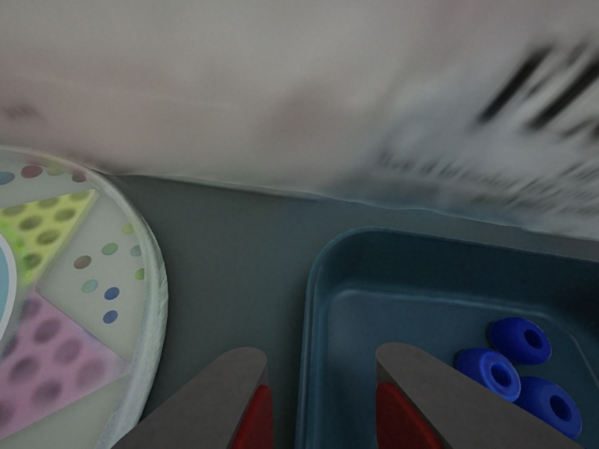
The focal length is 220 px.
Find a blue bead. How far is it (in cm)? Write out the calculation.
Position in the image: (521, 344)
Edge pixels: (520, 318), (520, 364)
Size in pixels = 364 − 318 = 46 px
Physical size ≈ 2.9 cm
Depth = focal length × physical size ÷ size in pixels = 220 × 2.9 ÷ 46 = 13.9 cm
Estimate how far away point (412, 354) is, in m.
0.08
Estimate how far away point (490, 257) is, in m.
0.14
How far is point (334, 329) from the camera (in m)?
0.15
